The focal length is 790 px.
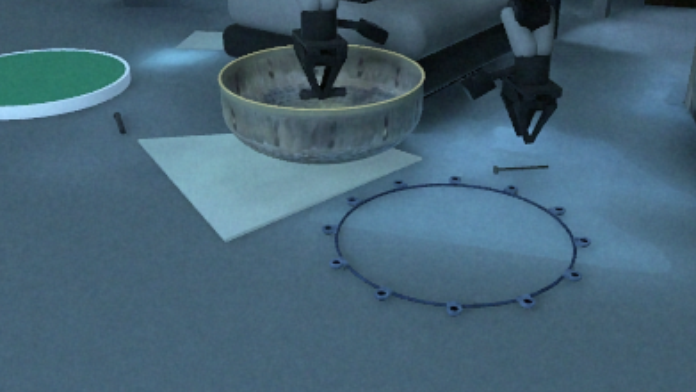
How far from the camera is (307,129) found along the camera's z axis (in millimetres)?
1144

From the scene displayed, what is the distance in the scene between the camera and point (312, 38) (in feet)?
3.98

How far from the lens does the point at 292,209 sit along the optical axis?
1172 mm

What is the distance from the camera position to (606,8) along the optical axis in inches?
84.44

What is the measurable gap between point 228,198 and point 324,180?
0.15 m

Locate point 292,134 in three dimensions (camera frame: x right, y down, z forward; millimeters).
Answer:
(-79, -89, 1152)

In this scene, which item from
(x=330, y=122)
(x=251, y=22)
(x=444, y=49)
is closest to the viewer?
(x=330, y=122)

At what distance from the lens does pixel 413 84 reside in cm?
133.7

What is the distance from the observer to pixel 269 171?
1.29 metres

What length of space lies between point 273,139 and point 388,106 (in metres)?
0.18

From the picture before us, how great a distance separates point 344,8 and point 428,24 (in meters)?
0.17

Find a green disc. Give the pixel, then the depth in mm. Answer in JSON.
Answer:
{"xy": [59, 72], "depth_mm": 1690}

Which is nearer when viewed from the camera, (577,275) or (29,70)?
(577,275)

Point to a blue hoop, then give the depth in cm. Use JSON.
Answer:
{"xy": [458, 309], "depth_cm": 94.1}

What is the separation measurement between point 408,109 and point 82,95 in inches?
27.69

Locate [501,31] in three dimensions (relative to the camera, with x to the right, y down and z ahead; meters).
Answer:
(0.317, -0.342, 1.623)

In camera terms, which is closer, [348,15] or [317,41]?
[317,41]

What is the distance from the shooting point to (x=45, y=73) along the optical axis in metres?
1.68

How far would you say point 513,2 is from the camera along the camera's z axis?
3.884ft
